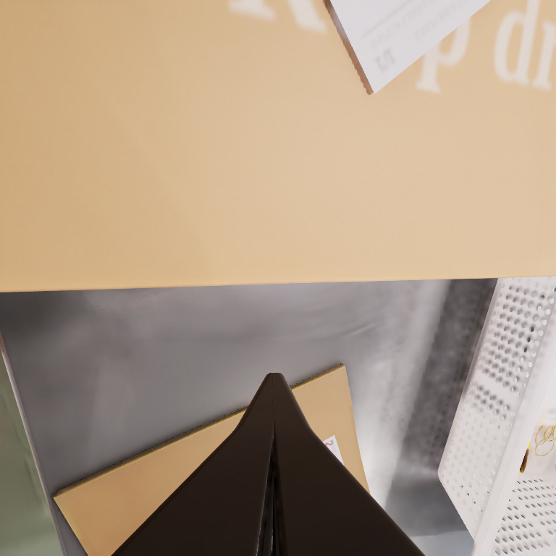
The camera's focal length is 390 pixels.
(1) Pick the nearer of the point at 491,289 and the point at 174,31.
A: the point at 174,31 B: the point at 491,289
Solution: A: the point at 174,31
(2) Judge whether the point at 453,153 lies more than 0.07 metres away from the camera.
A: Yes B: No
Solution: A: Yes
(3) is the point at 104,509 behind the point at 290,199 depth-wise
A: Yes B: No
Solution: A: Yes
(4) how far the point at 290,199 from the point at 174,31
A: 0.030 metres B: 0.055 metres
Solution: B: 0.055 metres
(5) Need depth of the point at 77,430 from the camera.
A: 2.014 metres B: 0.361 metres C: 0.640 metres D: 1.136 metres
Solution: B: 0.361 metres
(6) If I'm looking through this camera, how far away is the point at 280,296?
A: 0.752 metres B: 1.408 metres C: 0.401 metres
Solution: C: 0.401 metres
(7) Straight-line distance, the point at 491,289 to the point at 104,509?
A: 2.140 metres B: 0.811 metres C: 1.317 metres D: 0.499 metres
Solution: D: 0.499 metres
